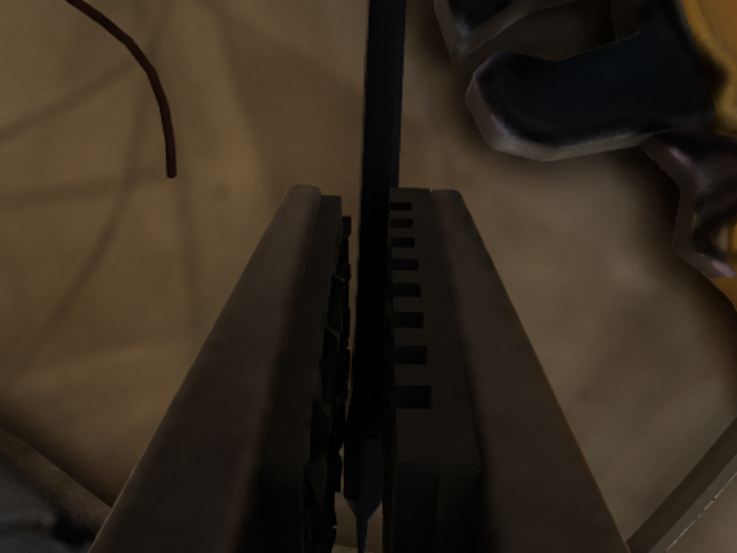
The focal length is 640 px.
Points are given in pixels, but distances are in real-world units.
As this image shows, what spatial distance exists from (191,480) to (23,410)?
9.8 centimetres

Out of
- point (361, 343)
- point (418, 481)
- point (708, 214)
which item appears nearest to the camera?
point (418, 481)

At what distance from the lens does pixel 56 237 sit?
0.113 metres

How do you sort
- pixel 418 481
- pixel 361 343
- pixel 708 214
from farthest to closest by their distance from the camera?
pixel 708 214
pixel 361 343
pixel 418 481

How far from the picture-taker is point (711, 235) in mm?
98

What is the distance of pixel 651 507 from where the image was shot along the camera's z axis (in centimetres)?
11.1

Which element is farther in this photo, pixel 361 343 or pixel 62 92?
pixel 62 92

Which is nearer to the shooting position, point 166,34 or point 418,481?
point 418,481

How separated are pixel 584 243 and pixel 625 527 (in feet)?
0.166

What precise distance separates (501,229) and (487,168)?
11mm

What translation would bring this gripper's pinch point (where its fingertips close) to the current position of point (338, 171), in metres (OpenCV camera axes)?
(-0.006, -0.020, 0.042)

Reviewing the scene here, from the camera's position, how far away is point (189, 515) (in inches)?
1.10

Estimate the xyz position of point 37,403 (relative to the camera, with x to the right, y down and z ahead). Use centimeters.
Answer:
(-5.7, 2.2, 11.3)

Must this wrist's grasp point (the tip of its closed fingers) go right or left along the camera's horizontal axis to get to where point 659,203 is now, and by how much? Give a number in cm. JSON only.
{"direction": "right", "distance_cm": 5.1}

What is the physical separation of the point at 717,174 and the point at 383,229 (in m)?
0.061

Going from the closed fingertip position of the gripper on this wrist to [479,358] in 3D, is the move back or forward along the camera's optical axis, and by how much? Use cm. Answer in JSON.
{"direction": "back", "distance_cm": 3.1}

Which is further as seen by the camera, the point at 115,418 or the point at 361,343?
the point at 115,418

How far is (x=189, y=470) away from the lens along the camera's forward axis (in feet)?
0.099

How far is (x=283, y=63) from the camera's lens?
112mm

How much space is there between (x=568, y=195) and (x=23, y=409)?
0.102 metres

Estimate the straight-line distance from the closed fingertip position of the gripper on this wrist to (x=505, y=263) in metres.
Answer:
0.048

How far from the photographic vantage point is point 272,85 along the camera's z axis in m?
0.112

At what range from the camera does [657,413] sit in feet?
0.363

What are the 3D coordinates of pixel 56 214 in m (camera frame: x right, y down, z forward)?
(-0.054, -0.011, 0.113)

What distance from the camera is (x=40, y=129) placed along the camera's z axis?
11.3 centimetres

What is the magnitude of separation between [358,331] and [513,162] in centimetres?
5.6

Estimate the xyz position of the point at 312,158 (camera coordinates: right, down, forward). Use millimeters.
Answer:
(-10, -21, 112)
